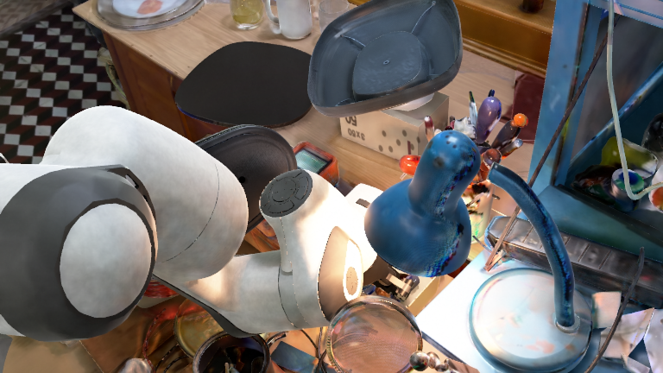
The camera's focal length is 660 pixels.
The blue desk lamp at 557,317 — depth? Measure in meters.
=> 0.737 m
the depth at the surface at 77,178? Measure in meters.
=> 0.386 m
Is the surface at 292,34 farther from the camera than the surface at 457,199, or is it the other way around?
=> the surface at 292,34
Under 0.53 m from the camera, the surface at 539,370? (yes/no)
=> no
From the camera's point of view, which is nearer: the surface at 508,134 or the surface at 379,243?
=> the surface at 379,243
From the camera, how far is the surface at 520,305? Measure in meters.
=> 0.772 m
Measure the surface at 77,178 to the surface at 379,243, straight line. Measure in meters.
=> 0.369 m
